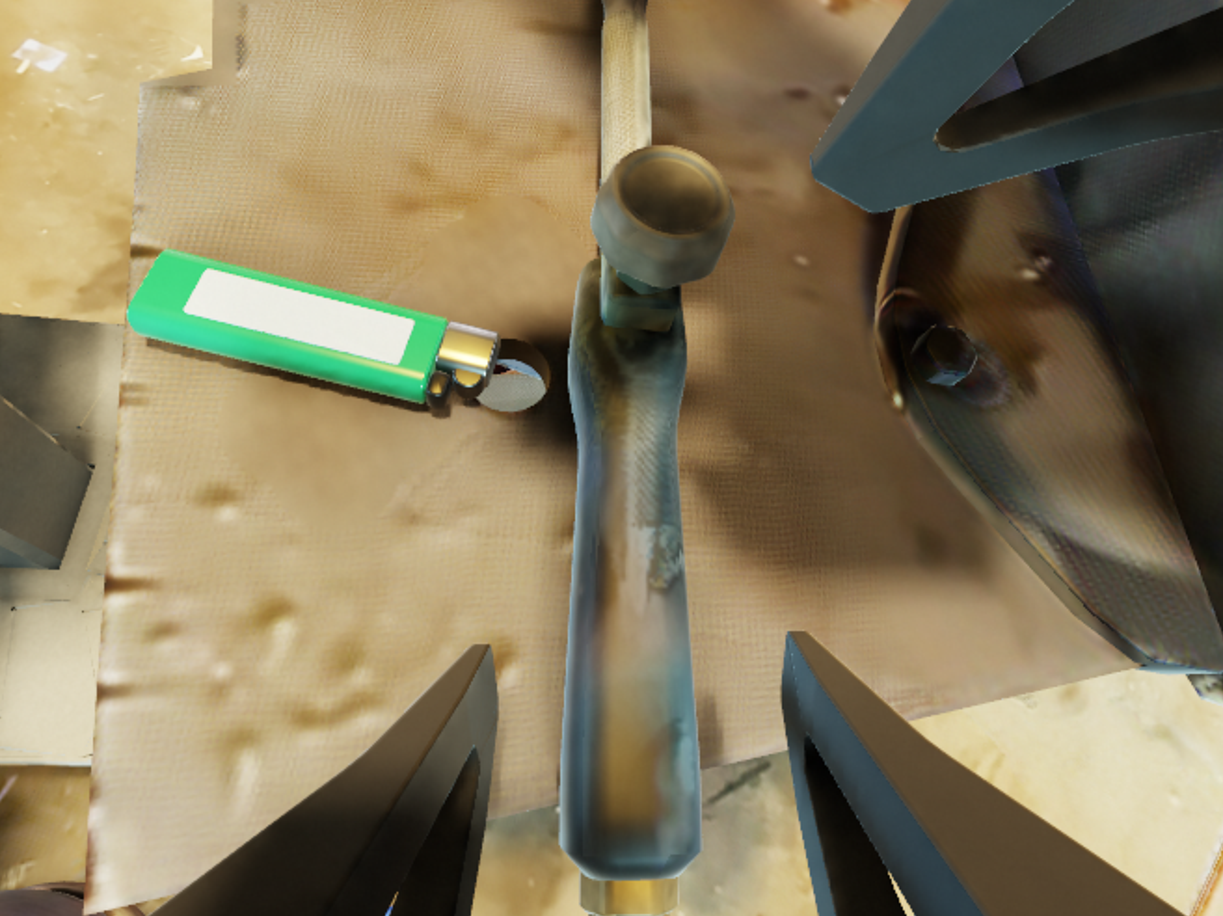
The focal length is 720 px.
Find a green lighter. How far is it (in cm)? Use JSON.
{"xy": [319, 345], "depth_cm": 16.6}
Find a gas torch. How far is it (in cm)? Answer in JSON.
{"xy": [607, 775], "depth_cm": 12.4}
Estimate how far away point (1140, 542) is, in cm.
18.8
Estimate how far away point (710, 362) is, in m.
0.197
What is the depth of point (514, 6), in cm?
23.7
